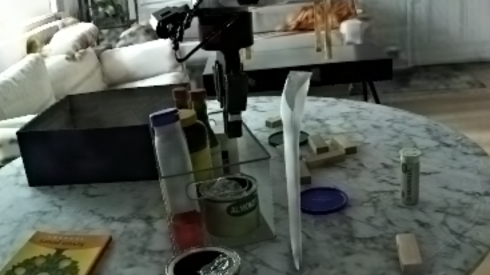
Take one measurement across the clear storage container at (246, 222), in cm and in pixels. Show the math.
Real size ≈ 14.7 cm
Edge pixels: (162, 199), (271, 177)
Size in pixels = √((271 − 162)² + (199 − 177)²) = 111 px
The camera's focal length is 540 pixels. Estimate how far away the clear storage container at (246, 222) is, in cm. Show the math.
Depth = focal length × real size ÷ size in pixels = 540 × 14.7 ÷ 111 = 71.5 cm
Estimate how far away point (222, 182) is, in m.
0.80
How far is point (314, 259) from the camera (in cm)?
70.0
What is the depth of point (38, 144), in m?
0.94
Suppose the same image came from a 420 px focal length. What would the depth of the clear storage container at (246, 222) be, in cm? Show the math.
Depth = focal length × real size ÷ size in pixels = 420 × 14.7 ÷ 111 = 55.6 cm
